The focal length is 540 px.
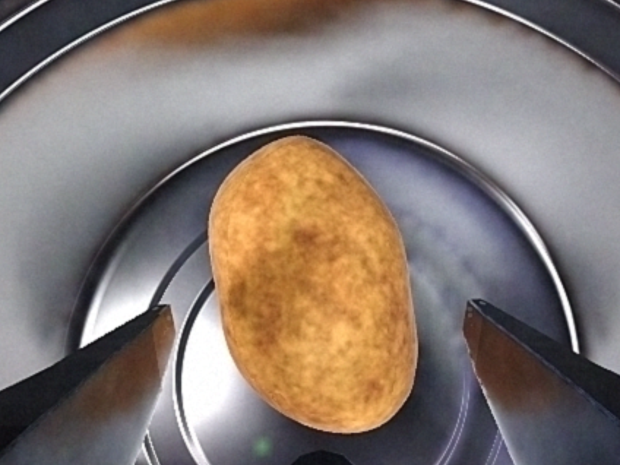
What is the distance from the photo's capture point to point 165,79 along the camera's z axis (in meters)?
0.153

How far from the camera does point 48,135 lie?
0.467 feet

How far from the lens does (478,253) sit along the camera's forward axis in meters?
0.202

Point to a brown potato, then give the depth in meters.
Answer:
(353,357), 0.146 meters

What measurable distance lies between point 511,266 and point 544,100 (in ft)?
0.254

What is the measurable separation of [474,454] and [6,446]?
164 mm

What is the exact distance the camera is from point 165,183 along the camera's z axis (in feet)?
0.678

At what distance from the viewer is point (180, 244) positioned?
20.4 cm

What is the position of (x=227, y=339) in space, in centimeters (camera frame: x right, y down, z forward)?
(-2.4, 3.2, 16.1)

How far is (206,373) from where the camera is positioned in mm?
198

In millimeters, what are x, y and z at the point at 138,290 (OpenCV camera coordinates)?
(-64, 21, 203)

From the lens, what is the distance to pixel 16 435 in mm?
77

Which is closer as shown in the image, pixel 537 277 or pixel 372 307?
pixel 372 307

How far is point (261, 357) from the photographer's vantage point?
0.501ft

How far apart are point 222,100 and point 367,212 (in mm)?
65

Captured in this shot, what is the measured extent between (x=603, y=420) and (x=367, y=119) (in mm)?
145
